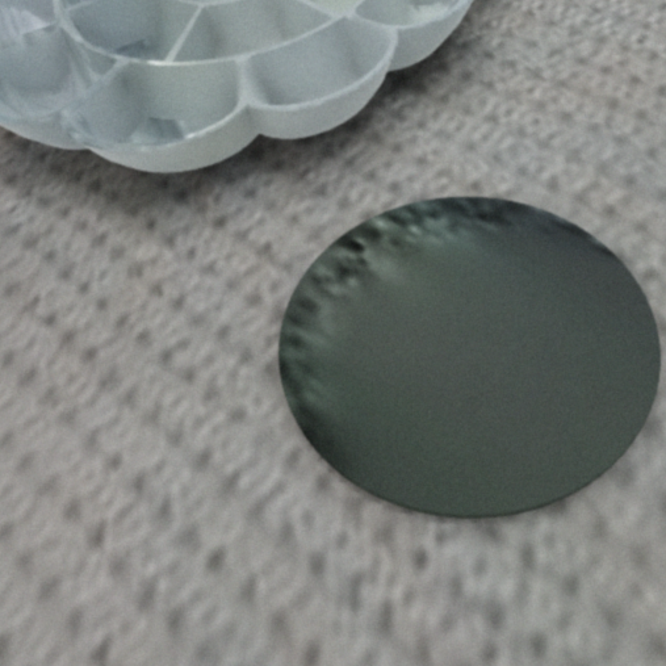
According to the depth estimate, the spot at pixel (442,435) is 12.6 cm from the camera.
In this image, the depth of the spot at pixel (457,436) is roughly 12.5 cm.
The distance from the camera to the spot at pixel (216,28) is 19.8 cm.
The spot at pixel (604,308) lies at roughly 13.6 cm from the camera.
